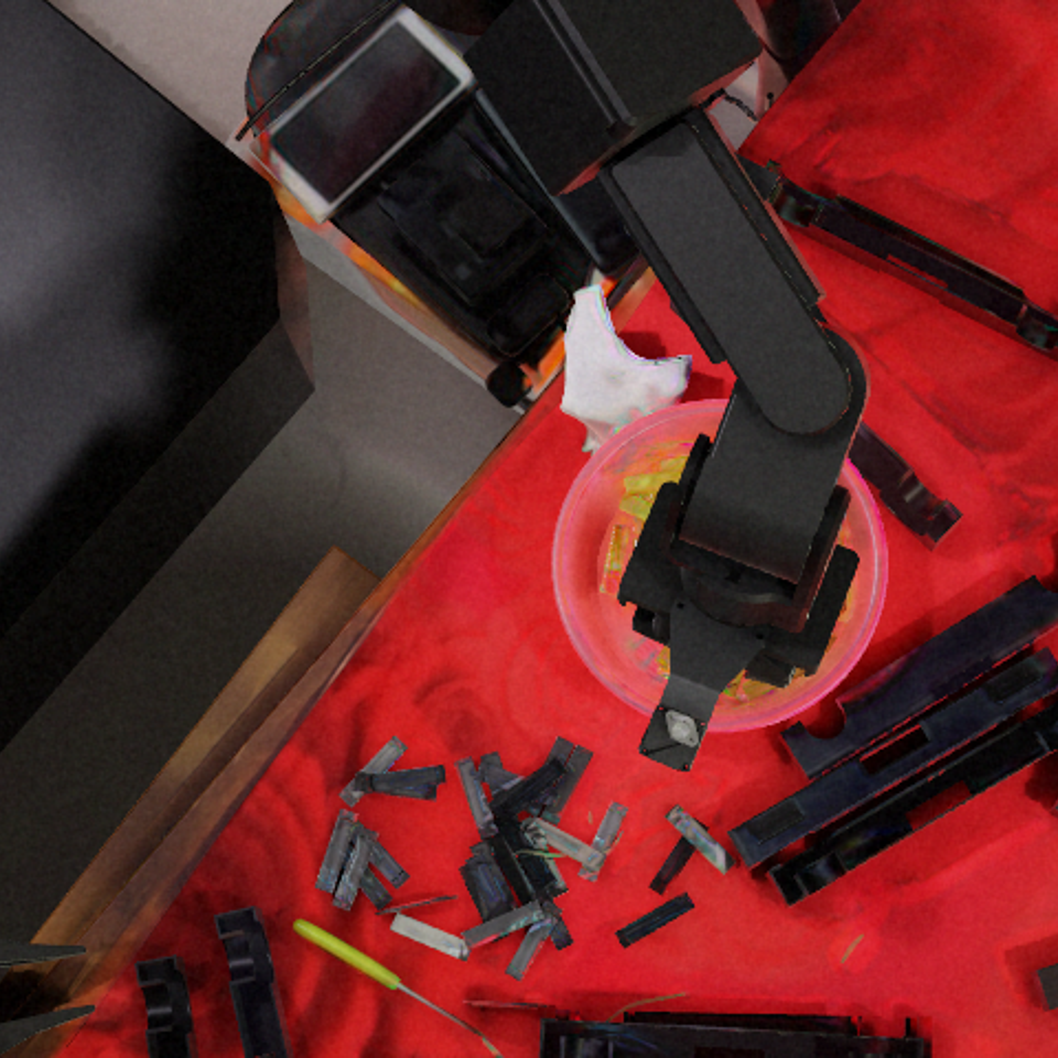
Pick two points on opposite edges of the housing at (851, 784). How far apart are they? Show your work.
True span ≈ 19.2 cm
Opposite edges: (736, 852), (1057, 665)
Span in the image = √((1057 - 736)² + (852 - 665)²) = 371 px
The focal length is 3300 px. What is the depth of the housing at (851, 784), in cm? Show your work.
Distance from the camera = focal length × true span / span in the image = 3300 × 19.2 / 371 = 170.8 cm
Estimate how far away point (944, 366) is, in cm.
176.1
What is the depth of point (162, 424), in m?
2.019
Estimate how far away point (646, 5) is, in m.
1.428
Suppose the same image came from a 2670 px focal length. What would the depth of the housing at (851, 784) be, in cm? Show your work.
Distance from the camera = focal length × true span / span in the image = 2670 × 19.2 / 371 = 138.2 cm
